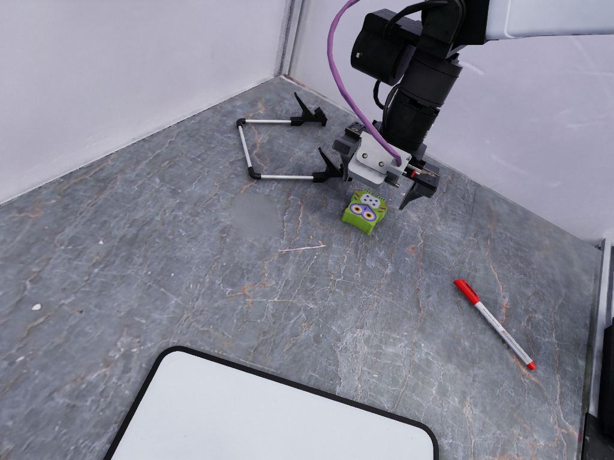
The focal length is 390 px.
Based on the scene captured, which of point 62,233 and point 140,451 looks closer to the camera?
point 140,451

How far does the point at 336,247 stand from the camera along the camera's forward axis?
550 millimetres

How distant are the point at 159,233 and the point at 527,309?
20.56 inches

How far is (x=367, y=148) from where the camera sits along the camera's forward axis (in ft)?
1.362

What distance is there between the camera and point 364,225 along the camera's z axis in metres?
0.575

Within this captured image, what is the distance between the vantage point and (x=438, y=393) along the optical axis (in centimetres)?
43.8

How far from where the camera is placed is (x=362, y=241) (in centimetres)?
57.0

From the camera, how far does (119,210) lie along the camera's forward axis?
50.7 centimetres

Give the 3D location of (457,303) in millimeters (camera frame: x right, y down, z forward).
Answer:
(207, 101, 532)

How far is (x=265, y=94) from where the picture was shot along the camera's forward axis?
0.780 m

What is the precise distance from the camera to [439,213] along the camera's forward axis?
2.143 feet

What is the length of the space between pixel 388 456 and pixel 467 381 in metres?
0.142

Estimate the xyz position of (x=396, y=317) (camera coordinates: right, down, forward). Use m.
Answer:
(0.114, 0.112, 0.493)

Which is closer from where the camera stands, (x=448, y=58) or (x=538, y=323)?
(x=448, y=58)

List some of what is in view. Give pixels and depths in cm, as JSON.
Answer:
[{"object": "green owl toy block", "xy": [361, 210], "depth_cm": 58.1}, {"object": "red capped marker", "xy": [470, 294], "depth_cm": 53.4}, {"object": "whiteboard stand", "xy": [295, 122], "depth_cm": 72.2}]

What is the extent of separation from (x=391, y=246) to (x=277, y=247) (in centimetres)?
17.3

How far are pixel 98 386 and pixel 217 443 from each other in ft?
0.414

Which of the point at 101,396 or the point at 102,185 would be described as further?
the point at 102,185
